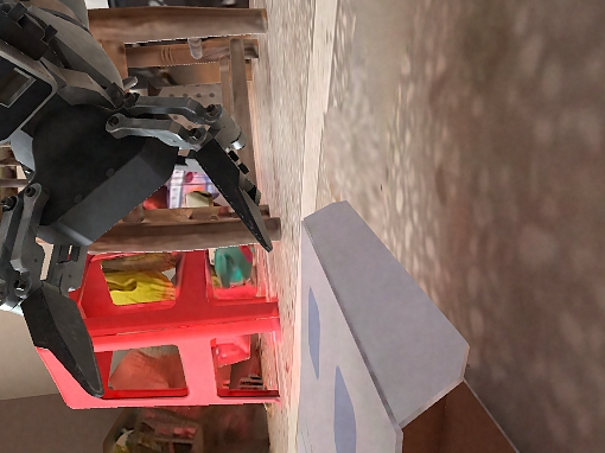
Of the spot at x=95, y=388 and the wooden chair @ x=106, y=29, the one with the larger depth is the wooden chair @ x=106, y=29.
From where the picture was taken, the spot at x=456, y=221 is about 19.0 cm away.
Relative to the camera, the spot at x=542, y=281 sits at a depth of 13.6 cm.
